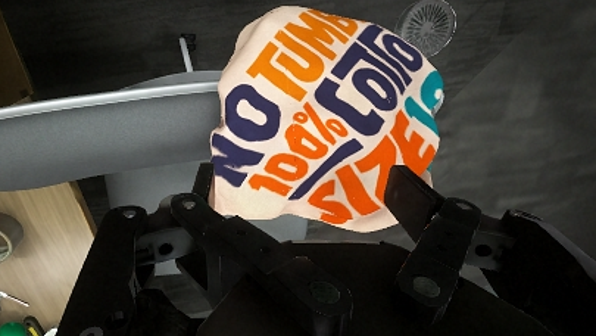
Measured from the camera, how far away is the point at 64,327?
63 millimetres

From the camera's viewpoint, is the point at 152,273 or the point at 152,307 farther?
the point at 152,273

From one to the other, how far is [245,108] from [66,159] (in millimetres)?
159

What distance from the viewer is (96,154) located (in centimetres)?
25.0

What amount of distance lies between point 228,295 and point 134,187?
784mm

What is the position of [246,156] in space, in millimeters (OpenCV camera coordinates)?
(-40, -8, 234)

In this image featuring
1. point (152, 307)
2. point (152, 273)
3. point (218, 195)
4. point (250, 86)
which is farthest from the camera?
point (218, 195)

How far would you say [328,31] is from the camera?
0.250 metres

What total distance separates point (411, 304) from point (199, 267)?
66 mm

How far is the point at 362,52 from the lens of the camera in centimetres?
25.1

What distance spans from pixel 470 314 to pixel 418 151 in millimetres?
184

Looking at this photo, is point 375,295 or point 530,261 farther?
point 530,261

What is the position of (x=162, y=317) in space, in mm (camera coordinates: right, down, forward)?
(-32, 35, 72)

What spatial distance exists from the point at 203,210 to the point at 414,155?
189 millimetres

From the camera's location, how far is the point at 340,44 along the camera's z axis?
0.817 feet

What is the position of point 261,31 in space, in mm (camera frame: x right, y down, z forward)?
(-29, -95, 233)

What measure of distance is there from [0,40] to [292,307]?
589 millimetres

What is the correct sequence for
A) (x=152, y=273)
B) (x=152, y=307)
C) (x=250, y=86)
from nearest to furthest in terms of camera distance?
(x=152, y=307) → (x=152, y=273) → (x=250, y=86)

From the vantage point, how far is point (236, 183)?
0.819ft

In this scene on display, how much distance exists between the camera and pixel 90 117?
224 millimetres

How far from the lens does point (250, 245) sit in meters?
0.084

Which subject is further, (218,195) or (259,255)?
(218,195)

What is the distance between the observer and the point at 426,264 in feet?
0.293
